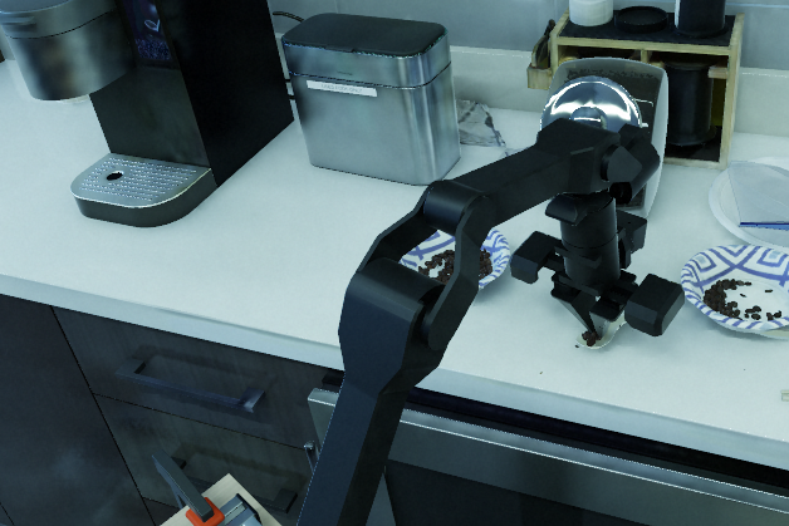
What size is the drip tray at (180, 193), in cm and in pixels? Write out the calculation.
Physical size ≈ 20.6 cm
Edge pixels: (71, 182), (202, 202)
Size in pixels = √((202 − 71)² + (202 − 182)²) = 133 px
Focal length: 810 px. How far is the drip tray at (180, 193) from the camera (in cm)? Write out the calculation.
Depth = focal length × physical size ÷ size in pixels = 810 × 20.6 ÷ 133 = 125.5 cm
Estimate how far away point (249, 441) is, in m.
1.148
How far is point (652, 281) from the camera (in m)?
0.830
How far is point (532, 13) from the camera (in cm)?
132.3
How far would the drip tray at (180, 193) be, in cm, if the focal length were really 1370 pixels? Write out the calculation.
Depth = focal length × physical size ÷ size in pixels = 1370 × 20.6 ÷ 133 = 212.2 cm
